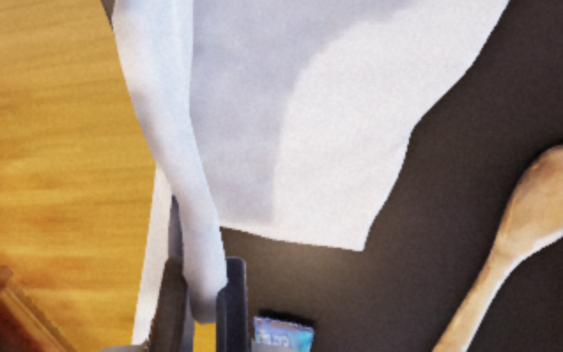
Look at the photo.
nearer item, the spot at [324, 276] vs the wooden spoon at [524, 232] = the wooden spoon at [524, 232]
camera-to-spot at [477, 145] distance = 284 millimetres
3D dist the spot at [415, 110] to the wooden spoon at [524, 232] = 112 millimetres
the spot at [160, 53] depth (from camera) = 92 millimetres
